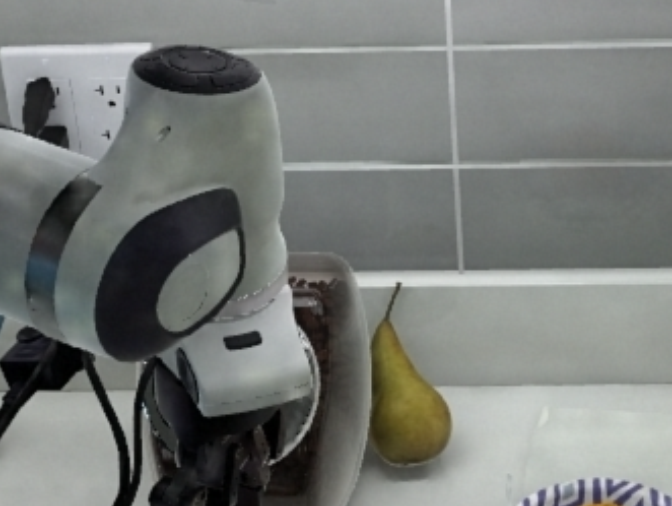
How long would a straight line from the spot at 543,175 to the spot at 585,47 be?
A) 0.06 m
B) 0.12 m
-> B)
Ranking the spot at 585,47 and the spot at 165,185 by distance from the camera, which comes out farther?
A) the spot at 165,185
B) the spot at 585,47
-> B)
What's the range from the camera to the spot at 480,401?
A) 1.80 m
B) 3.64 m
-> A)
